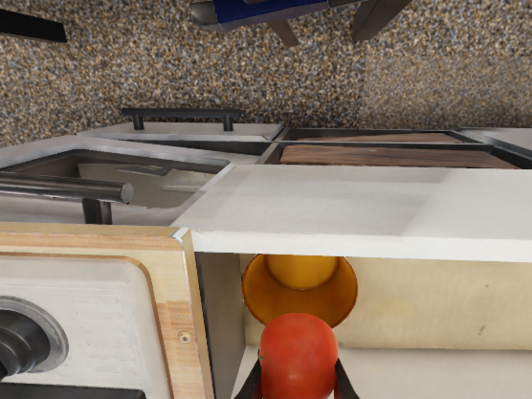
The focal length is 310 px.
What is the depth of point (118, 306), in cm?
15.0
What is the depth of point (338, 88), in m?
0.617
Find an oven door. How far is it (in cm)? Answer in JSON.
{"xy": [205, 134], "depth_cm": 48.8}
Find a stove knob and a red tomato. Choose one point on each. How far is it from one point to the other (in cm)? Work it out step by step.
Stove knob: at (14, 348), depth ≈ 14.5 cm
Red tomato: at (287, 376), depth ≈ 14.6 cm
Difference in the image plane ≈ 12.9 cm
Depth difference = 14.6 - 14.5 = 0.1 cm
Total distance = √(difference in the image plane² + depth difference²) = √(12.9² + 0.1²) = 12.9 cm
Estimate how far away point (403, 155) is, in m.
0.420
